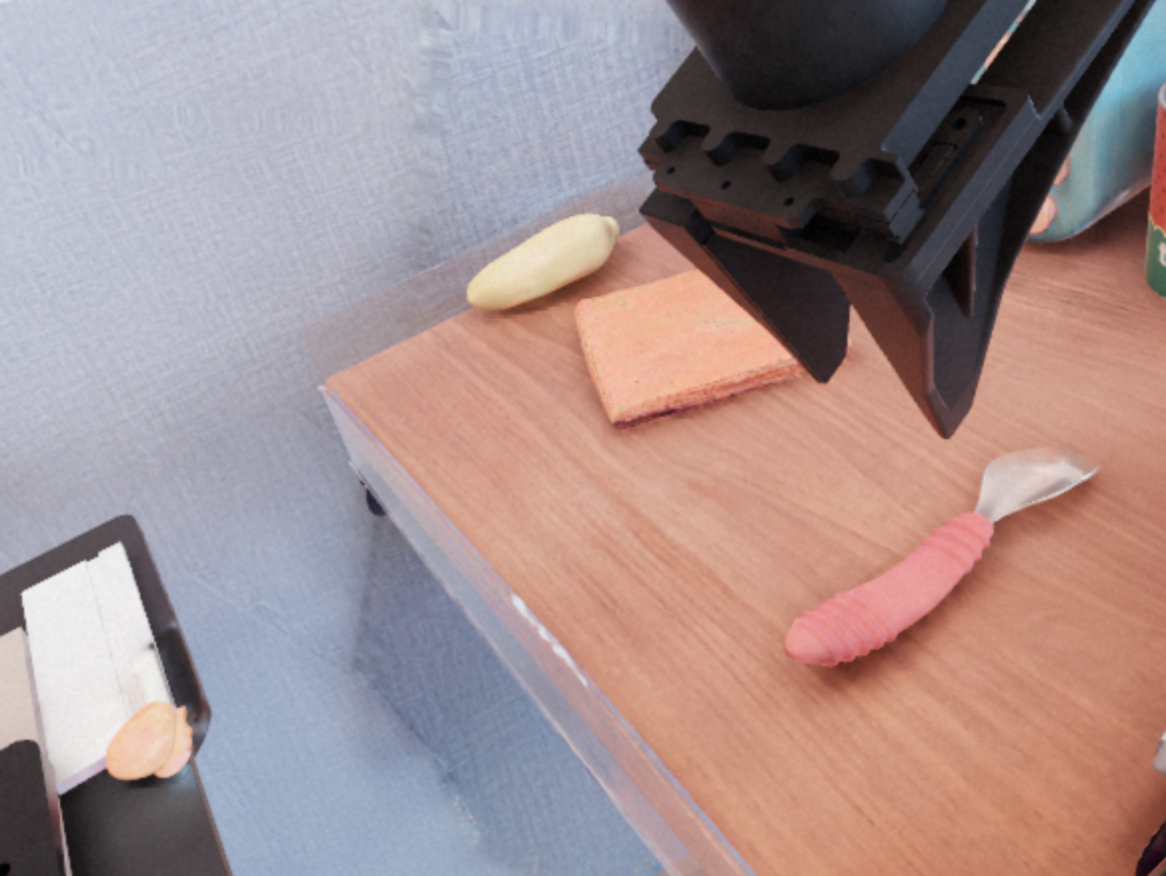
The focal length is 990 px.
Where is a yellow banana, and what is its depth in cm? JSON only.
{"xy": [543, 255], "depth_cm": 50.8}
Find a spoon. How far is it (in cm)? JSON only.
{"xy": [900, 600], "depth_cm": 29.5}
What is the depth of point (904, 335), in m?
0.22
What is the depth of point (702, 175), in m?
0.23
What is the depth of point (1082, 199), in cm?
43.1
